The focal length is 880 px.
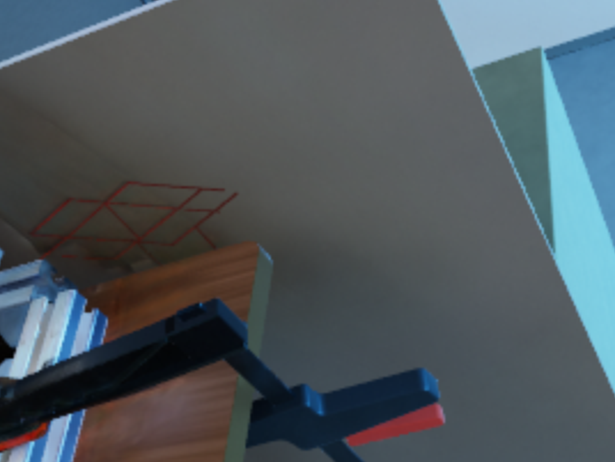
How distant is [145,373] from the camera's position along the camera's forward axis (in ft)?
1.668

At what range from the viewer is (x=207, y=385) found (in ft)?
1.788

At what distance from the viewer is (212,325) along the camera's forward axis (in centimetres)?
47.3

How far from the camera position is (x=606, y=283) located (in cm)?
89.9

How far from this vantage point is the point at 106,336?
623mm

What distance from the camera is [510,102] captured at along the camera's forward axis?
79.8 cm
